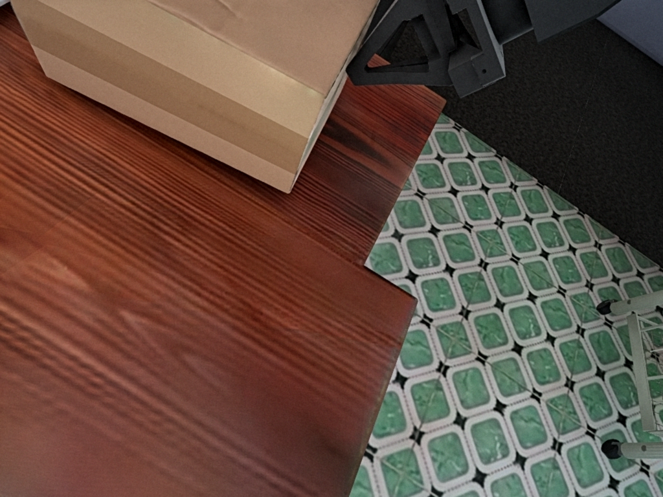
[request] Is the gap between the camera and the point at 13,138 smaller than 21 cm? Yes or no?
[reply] no
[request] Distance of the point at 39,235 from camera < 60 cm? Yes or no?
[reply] yes
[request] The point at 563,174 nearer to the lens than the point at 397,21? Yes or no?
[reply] no
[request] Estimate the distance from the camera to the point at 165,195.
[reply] The point at 165,195 sits about 32.4 cm away.
